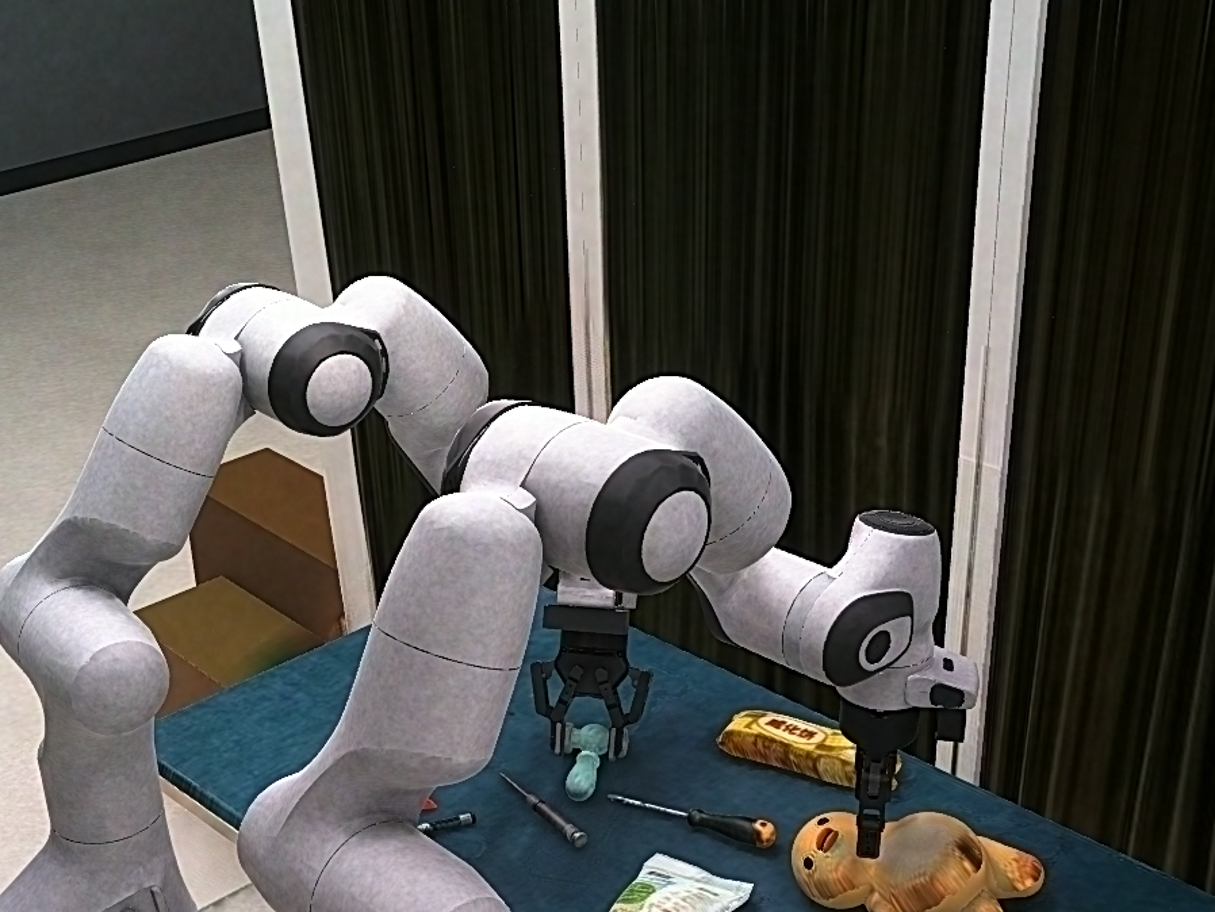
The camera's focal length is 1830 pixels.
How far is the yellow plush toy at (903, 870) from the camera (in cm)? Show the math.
Actual size ≈ 24.6 cm
Opposite edges: (791, 858), (1040, 886)
Size in the image = √((1040 - 791)² + (886 - 858)²) = 251 px
Depth = focal length · actual size / size in the image = 1830 · 24.6 / 251 = 179.4 cm
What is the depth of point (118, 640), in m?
1.59
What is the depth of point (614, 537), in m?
1.25
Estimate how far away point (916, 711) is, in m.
1.72
